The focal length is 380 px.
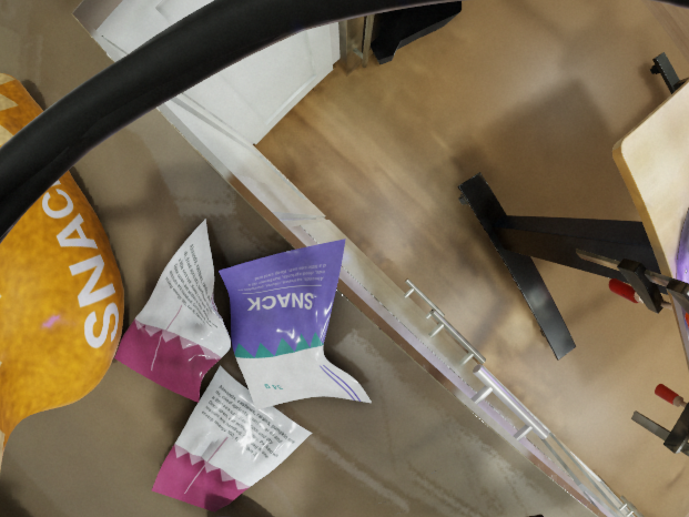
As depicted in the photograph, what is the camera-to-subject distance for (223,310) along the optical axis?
0.232m

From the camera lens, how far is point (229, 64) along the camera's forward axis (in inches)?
1.37

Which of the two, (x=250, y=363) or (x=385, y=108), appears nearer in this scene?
(x=250, y=363)

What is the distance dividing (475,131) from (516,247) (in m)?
0.409

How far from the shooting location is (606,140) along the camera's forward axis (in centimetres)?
107.4

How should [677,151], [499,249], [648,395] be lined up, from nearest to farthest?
[677,151]
[499,249]
[648,395]

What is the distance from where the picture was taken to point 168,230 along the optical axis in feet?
0.747

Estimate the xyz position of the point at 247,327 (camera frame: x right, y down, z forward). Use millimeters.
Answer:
(-57, 41, 216)

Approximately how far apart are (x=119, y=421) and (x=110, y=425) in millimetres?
13

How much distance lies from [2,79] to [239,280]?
9.31 inches

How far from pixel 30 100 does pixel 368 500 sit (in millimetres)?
393

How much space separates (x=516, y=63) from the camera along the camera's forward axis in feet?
3.471

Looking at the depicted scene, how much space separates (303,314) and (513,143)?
3.656 feet

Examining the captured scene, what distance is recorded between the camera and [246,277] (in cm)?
21.9

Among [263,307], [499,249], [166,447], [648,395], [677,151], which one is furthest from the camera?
[648,395]

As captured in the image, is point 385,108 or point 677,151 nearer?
point 677,151

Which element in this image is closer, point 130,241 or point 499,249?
point 130,241

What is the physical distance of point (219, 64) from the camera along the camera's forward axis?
3.4 centimetres

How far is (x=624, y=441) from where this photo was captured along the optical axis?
1.204 meters

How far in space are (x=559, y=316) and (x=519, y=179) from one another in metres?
0.461

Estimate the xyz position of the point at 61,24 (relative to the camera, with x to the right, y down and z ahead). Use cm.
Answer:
(-24.0, -19.1, 21.2)

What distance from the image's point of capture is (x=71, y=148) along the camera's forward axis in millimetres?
35

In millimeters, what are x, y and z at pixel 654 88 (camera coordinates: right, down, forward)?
(1217, -683, 1037)
